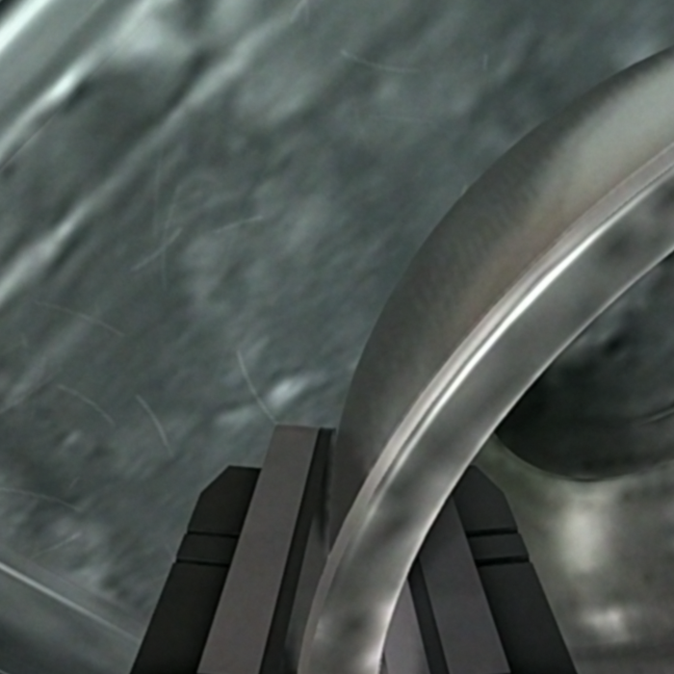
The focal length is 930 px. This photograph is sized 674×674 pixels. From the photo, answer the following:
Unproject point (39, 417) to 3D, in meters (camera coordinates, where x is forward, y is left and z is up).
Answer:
(0.184, 0.058, -0.016)

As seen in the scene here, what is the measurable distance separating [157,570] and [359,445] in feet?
0.42

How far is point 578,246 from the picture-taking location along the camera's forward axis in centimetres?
6.8

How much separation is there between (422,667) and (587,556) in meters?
0.09

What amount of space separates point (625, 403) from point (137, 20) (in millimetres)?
101

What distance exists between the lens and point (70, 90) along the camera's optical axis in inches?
6.01

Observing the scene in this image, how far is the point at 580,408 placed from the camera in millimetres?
151

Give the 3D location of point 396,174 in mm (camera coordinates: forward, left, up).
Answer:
(174, -11, 31)

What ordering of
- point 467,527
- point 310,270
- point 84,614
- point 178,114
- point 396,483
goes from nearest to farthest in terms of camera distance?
point 396,483 < point 467,527 < point 178,114 < point 310,270 < point 84,614

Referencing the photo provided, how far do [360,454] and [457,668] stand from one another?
0.080 ft

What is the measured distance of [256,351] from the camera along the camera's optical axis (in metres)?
0.19

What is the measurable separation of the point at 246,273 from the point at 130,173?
3.0cm

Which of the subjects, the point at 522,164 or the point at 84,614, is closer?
the point at 522,164

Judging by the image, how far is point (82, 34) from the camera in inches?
5.77

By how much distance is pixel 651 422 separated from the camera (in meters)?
0.16

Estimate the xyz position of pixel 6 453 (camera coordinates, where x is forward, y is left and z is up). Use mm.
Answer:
(187, 66, -23)

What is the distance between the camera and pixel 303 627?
0.09 m

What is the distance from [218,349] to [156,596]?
0.217 ft

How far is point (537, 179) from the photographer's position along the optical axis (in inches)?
3.44

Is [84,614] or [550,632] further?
[84,614]

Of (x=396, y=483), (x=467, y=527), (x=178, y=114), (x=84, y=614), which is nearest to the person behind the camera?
(x=396, y=483)

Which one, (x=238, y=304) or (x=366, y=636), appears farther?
(x=238, y=304)

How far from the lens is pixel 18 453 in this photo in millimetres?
187
